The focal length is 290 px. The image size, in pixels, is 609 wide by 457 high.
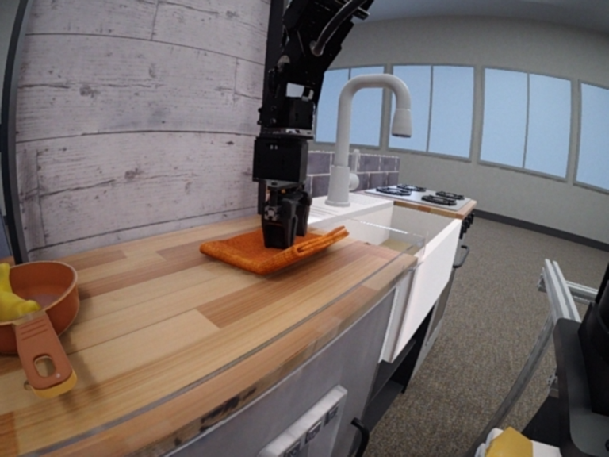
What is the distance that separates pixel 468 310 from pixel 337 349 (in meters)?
1.20

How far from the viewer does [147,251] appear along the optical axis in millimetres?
263

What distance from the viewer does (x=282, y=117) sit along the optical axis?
247mm

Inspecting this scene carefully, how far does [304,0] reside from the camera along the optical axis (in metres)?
0.17

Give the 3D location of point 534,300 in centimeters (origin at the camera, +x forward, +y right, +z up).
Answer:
(118.8, 126.3, -39.4)

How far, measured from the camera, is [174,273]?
0.22 metres

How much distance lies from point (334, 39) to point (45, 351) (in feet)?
0.92

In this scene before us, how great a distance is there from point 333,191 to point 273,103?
0.29 metres

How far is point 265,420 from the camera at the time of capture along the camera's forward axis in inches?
6.55

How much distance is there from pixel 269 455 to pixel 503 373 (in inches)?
37.46

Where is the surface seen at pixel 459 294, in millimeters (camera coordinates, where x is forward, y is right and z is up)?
(1283, 784, -335)

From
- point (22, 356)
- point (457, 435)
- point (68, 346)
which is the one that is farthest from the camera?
point (457, 435)

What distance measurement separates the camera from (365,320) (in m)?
0.26

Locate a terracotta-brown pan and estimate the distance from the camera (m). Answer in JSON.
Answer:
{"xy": [50, 275], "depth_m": 0.158}

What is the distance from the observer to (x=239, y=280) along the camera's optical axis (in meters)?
0.22

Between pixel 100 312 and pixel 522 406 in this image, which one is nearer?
pixel 100 312

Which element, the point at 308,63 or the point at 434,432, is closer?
the point at 308,63

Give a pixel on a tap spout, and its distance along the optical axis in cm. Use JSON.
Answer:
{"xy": [392, 82], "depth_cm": 41.4}

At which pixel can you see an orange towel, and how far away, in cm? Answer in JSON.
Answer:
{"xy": [228, 251], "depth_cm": 24.9}

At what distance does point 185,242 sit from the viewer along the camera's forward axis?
0.974ft
